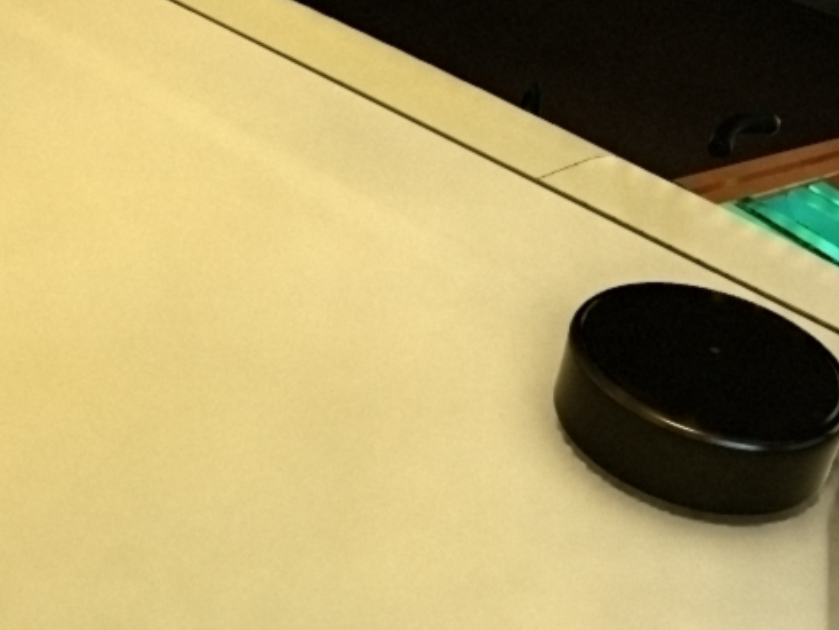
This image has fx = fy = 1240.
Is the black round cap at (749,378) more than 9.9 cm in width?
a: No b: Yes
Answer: a
